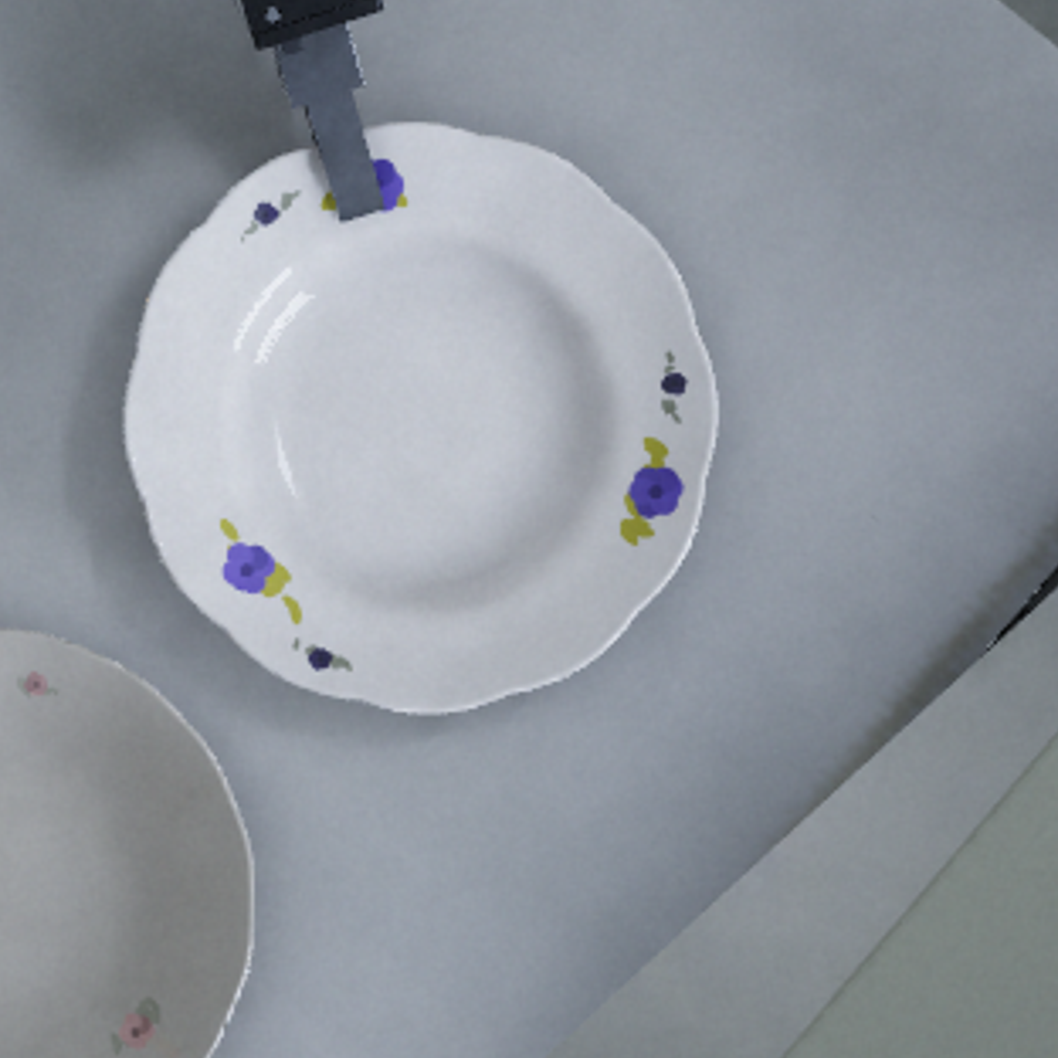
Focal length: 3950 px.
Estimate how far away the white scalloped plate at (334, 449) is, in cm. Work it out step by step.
True size ≈ 19.9 cm
Edge pixels: (205, 220), (633, 613)
Size in pixels = √((633 − 205)² + (613 − 220)²) = 581 px
Distance from the camera = focal length × true size / size in pixels = 3950 × 19.9 / 581 = 135.3 cm
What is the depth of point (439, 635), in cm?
135.3
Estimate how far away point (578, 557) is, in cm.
135.6
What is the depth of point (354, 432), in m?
1.38
